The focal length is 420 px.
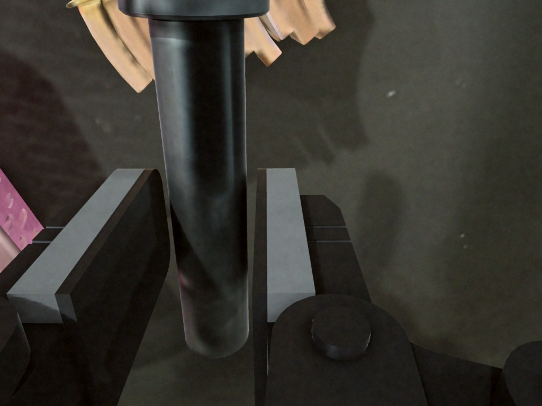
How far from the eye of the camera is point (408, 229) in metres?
0.270

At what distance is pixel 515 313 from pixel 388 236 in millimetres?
146

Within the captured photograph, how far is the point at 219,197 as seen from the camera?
70mm

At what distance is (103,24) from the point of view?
0.428 feet

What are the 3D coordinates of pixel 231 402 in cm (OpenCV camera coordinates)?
(-3.0, 15.3, 32.1)

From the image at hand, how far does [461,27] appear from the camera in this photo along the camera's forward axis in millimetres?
214

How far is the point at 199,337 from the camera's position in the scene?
86 millimetres

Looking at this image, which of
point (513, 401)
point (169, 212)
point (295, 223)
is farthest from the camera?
point (169, 212)

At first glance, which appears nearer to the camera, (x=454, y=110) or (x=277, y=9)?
(x=277, y=9)

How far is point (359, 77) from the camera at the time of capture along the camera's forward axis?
0.712ft

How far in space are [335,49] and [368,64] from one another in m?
0.020

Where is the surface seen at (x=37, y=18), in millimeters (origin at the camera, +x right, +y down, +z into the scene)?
(-100, -79, 180)

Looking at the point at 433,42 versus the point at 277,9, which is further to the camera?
the point at 433,42

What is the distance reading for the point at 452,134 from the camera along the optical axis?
24.3cm

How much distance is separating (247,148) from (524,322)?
27.2 cm

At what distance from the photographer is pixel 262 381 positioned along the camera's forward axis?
0.050 metres

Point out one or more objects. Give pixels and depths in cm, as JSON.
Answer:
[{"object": "dark grey stepped cylinder", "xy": [192, 97], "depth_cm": 6.2}]

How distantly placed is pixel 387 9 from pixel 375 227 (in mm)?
126
